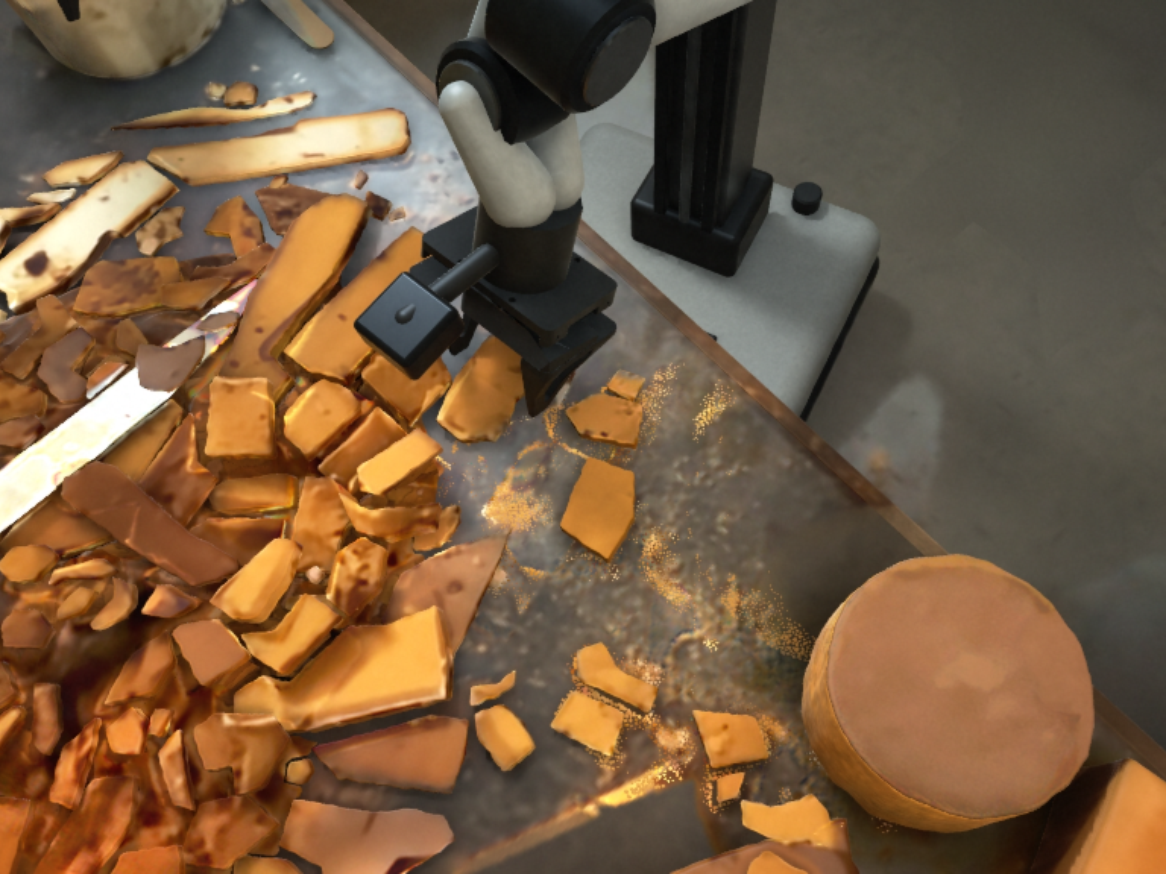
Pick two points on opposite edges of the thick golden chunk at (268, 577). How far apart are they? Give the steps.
Physical size ~ 5.6 cm
Edges: (229, 617), (302, 544)
Apparent size = sqrt((302 - 229)**2 + (617 - 544)**2) = 103 px
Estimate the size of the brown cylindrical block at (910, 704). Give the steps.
Physical size ~ 14.3 cm
Edges: (809, 738), (1082, 647)
Apparent size = sqrt((1082 - 809)**2 + (738 - 647)**2) = 288 px
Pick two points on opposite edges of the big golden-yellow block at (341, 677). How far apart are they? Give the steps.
Physical size ~ 12.7 cm
Edges: (234, 703), (452, 651)
Apparent size = sqrt((452 - 234)**2 + (703 - 651)**2) = 224 px
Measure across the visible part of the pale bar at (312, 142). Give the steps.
Physical size ~ 18.8 cm
Edges: (158, 167), (408, 128)
Apparent size = sqrt((408 - 158)**2 + (167 - 128)**2) = 253 px
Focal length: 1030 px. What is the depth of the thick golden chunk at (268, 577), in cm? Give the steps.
Distance = focal length * physical size / apparent size = 1030 * 5.6 / 103 = 56.0 cm
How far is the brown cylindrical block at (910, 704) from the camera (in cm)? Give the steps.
Distance = focal length * physical size / apparent size = 1030 * 14.3 / 288 = 51.1 cm
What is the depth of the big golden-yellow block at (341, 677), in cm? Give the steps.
Distance = focal length * physical size / apparent size = 1030 * 12.7 / 224 = 58.4 cm
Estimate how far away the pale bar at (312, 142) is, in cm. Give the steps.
Distance = focal length * physical size / apparent size = 1030 * 18.8 / 253 = 76.5 cm
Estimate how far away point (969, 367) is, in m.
1.566
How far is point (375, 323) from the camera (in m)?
0.536
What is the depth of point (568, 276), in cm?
59.7
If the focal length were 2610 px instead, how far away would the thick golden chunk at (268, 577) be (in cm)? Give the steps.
Distance = focal length * physical size / apparent size = 2610 * 5.6 / 103 = 141.9 cm
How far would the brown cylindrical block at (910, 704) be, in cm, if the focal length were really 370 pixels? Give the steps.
Distance = focal length * physical size / apparent size = 370 * 14.3 / 288 = 18.4 cm
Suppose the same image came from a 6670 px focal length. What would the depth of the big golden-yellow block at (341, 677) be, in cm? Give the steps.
Distance = focal length * physical size / apparent size = 6670 * 12.7 / 224 = 378.2 cm
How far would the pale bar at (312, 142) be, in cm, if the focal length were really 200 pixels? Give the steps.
Distance = focal length * physical size / apparent size = 200 * 18.8 / 253 = 14.9 cm
